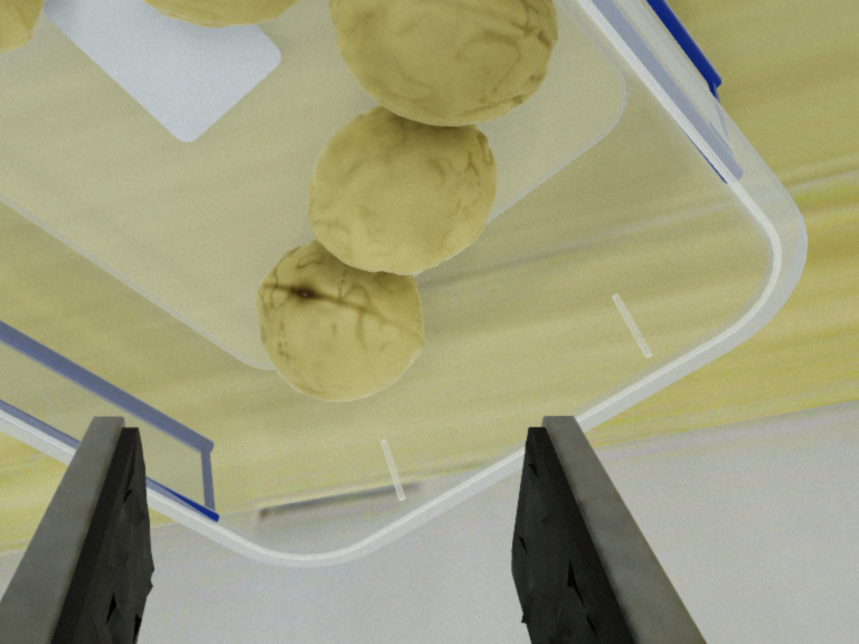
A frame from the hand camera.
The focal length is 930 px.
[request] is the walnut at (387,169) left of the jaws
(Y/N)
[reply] N
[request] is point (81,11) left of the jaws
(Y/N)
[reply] Y
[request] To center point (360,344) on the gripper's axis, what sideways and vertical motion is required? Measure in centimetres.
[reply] 0.8 centimetres right / 1.7 centimetres down
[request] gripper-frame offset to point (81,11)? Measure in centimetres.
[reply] 4.9 centimetres left / 4.9 centimetres up / 9.3 centimetres forward
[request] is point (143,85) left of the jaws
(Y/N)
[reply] Y
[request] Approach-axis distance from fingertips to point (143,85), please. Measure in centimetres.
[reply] ~9.8 centimetres
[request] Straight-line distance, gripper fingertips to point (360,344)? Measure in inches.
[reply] ~3.0 inches
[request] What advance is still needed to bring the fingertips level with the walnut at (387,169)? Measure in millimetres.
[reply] ~72 millimetres
